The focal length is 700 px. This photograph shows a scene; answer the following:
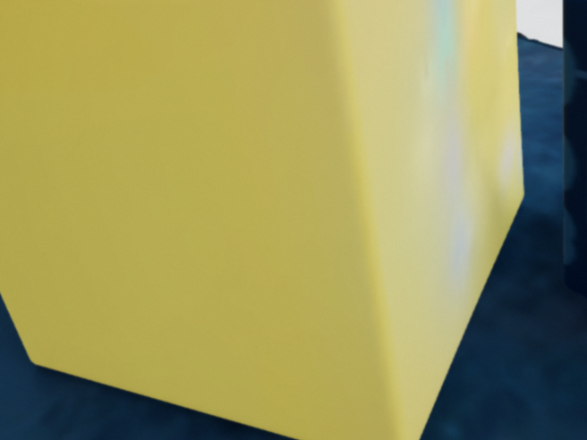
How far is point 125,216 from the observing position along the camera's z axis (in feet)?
0.307

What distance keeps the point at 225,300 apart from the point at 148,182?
0.018m

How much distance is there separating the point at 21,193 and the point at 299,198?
0.150 feet

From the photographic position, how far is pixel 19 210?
4.12 inches

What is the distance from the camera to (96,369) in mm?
119

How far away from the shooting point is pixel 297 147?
0.242 ft

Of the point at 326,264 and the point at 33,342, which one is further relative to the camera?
the point at 33,342

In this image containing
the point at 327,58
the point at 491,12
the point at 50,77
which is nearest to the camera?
the point at 327,58

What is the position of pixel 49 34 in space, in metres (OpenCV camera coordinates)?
(-0.028, -0.021, 0.082)

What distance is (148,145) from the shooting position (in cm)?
8.4

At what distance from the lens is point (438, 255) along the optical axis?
97 millimetres

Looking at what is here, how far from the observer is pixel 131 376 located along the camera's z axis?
0.376 feet

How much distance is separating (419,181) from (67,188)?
47 mm

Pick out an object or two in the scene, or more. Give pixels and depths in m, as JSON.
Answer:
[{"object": "yellow cube", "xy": [243, 224], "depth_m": 0.084}]

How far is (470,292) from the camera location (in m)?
0.113

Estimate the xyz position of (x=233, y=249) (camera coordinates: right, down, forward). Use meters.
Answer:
(-0.007, 0.003, 0.087)
